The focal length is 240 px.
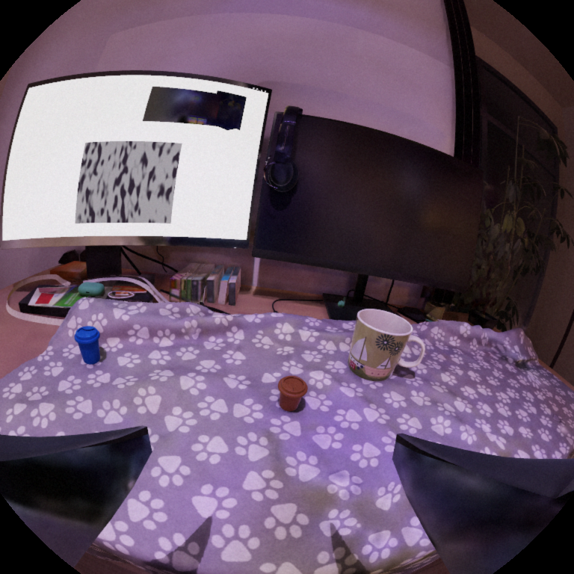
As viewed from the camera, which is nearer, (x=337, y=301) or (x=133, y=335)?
(x=133, y=335)

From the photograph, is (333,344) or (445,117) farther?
(445,117)

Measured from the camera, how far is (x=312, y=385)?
313 mm

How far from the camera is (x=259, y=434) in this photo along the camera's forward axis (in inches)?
8.64

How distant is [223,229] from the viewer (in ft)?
1.623

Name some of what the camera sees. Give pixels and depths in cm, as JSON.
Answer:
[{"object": "black headphones", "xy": [282, 161], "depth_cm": 43.7}, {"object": "lit monitor", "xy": [179, 172], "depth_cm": 42.0}, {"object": "coffee cup", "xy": [366, 353], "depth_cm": 32.3}, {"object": "potted plant", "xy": [476, 315], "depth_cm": 62.8}, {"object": "dark monitor", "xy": [403, 190], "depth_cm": 49.4}]

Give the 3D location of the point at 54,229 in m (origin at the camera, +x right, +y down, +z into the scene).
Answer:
(-0.478, -0.119, 0.326)

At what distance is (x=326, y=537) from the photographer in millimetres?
116

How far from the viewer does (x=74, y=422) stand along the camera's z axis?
15.5cm

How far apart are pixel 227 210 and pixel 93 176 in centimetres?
30.2

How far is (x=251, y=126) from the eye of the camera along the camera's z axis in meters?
0.450

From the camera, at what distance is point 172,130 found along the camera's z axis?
0.384m

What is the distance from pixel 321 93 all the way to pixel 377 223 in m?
0.409

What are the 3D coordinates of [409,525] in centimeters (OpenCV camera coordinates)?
(10.7, 20.8, 11.8)

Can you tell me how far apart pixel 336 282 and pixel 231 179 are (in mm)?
406

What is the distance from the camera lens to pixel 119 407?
0.676 ft

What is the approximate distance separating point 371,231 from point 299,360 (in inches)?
13.10

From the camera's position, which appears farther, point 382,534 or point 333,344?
point 333,344
